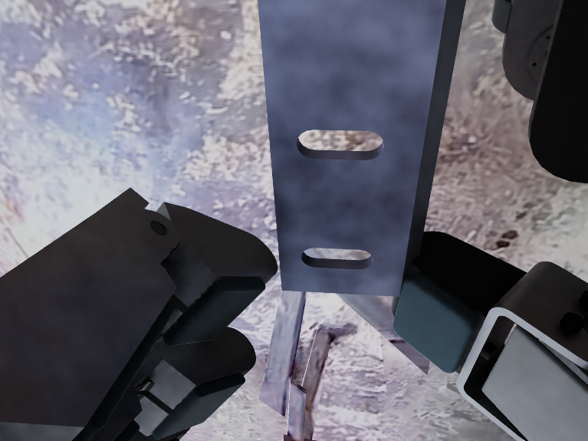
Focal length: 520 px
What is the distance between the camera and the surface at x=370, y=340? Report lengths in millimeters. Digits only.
1538
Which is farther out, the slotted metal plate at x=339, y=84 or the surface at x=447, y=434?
surface at x=447, y=434
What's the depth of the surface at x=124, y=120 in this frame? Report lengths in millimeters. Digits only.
1097
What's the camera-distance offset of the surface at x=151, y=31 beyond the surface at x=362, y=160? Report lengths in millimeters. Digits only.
850
